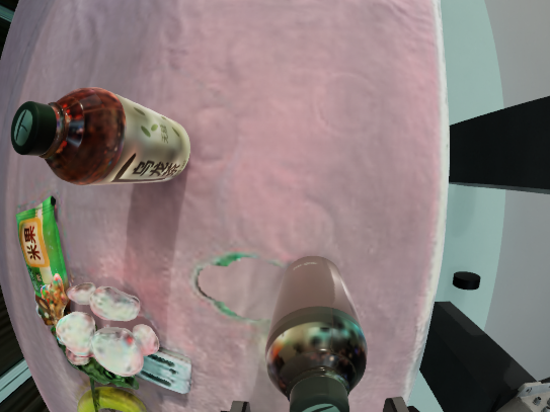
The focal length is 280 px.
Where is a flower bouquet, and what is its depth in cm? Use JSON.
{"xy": [84, 344], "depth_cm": 22.5}
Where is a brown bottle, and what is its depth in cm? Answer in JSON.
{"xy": [318, 327], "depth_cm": 14.3}
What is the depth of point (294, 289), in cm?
20.2
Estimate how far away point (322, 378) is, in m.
0.121
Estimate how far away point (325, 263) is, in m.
0.262
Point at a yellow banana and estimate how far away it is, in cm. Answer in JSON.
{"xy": [123, 397], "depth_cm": 31.2}
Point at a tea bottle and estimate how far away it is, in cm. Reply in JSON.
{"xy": [103, 119], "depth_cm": 12.7}
